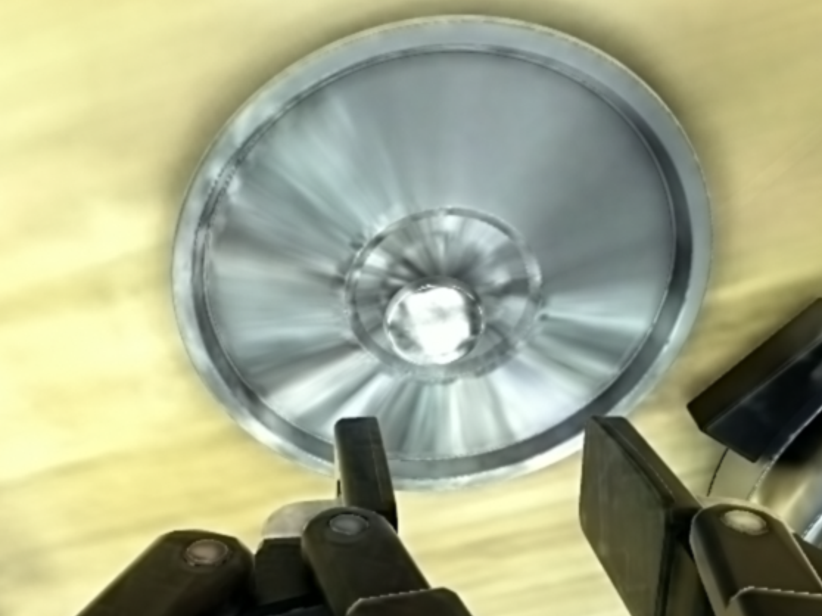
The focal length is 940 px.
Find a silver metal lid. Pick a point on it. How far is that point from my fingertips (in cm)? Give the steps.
Where the fingertips would meet: at (480, 463), depth ≈ 16.9 cm
Silver metal lid: at (448, 280), depth ≈ 20.0 cm
Ahead = object depth - fingertip depth = 20.0 - 16.9 = 3.1 cm
Right of the fingertips ≈ -0.1 cm
Down from the fingertips ≈ -3.3 cm
Total distance = √(ahead² + right² + down²) = √(3.1² + (-0.1)² + (-3.3)²) = 4.5 cm
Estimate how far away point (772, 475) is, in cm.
22.4
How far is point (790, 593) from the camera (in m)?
0.099
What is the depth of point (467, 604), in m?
0.273
